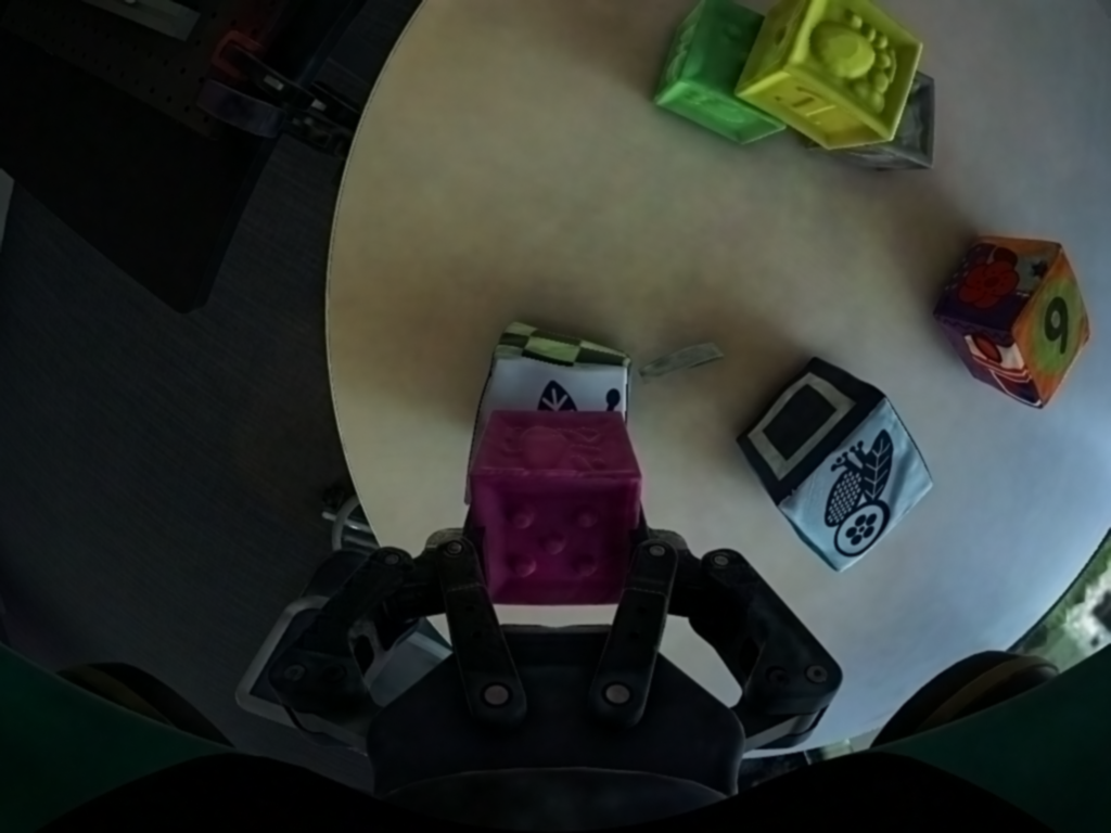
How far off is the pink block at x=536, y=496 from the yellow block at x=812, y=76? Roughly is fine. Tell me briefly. Estimated: 18cm.
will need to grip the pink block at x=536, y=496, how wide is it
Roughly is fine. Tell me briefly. Approximately 5cm.
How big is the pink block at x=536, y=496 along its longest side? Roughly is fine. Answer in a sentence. It's 7cm long.
